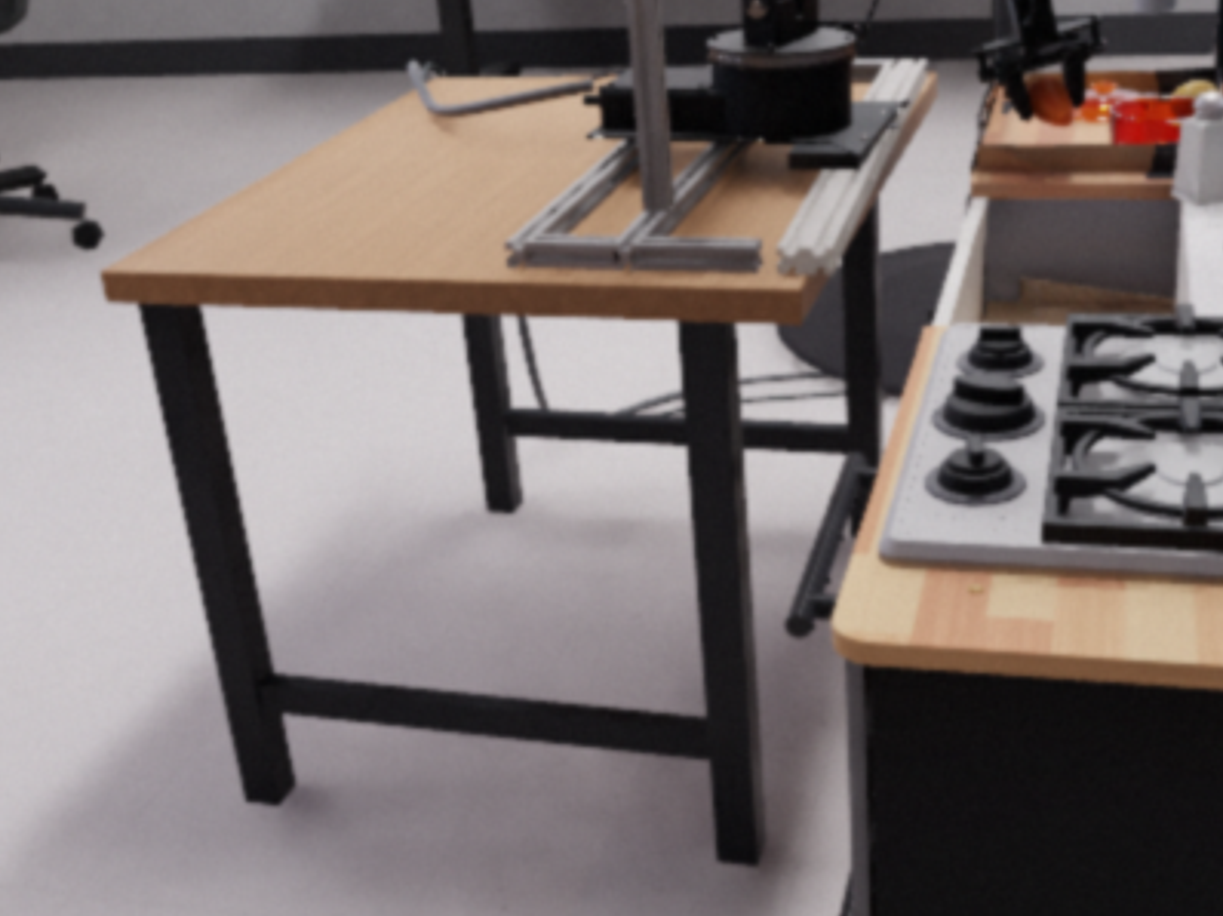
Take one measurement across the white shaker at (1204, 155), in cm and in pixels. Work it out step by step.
Real size ≈ 8.1 cm
Endpoints: (1204, 92), (1204, 205)
Apparent size = 205 − 92 = 113 px
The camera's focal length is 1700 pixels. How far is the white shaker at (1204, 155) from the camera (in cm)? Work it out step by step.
Distance = focal length × real size / apparent size = 1700 × 8.1 / 113 = 121.9 cm
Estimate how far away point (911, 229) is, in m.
3.00
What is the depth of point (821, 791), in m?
1.52
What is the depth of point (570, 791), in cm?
155.0
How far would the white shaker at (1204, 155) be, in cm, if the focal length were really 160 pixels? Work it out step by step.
Distance = focal length × real size / apparent size = 160 × 8.1 / 113 = 11.5 cm
